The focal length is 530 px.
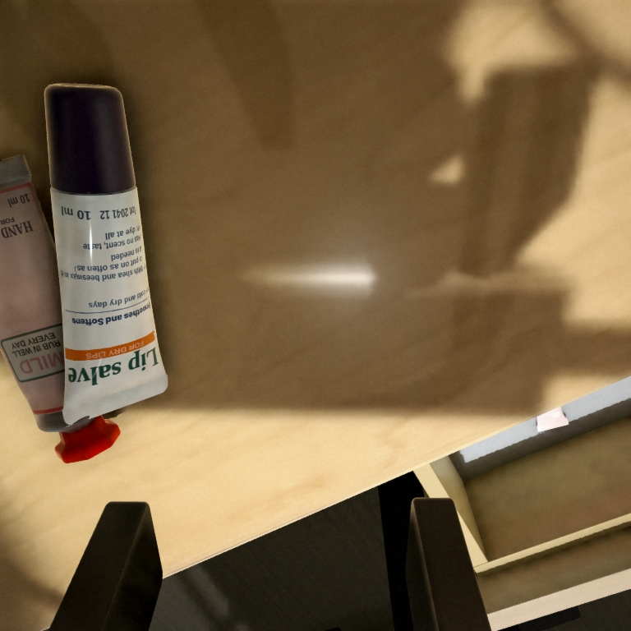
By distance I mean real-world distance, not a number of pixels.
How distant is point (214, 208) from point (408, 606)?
0.532 meters

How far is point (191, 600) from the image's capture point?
136.2cm

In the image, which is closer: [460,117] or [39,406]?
[460,117]

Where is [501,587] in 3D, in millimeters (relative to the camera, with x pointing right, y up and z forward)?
(128, -187, 365)

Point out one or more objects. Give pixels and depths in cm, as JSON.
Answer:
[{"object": "white tube", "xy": [99, 325], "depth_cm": 13.0}]

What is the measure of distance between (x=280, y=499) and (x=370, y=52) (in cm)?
13.6

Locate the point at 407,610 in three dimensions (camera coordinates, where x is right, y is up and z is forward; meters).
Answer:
(0.094, -0.298, 0.537)

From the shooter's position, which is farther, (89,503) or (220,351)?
(89,503)

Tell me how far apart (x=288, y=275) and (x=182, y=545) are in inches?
4.36

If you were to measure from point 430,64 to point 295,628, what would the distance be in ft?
5.110

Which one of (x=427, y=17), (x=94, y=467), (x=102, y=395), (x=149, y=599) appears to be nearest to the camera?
(x=149, y=599)

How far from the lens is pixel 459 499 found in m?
0.382

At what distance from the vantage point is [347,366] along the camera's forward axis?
0.154m

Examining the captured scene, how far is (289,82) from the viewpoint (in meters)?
0.121

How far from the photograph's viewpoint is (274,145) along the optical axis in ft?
0.417

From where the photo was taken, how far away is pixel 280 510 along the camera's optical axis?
0.180 metres

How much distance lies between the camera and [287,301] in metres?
0.145

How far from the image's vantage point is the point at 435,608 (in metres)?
0.075
